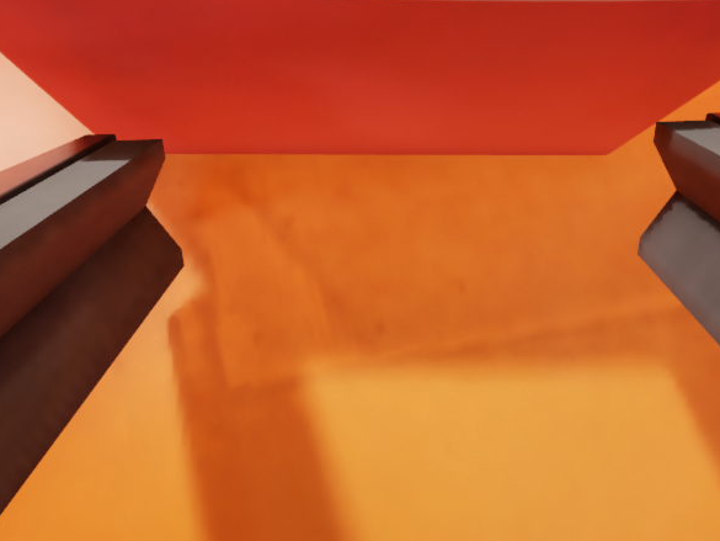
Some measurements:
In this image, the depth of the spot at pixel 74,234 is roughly 2.8 inches.
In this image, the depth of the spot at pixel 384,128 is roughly 4.4 inches.
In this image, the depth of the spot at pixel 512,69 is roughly 3.6 inches.
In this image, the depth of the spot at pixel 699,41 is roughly 3.4 inches.
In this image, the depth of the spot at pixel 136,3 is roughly 2.9 inches.
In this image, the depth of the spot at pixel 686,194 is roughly 3.6 inches.
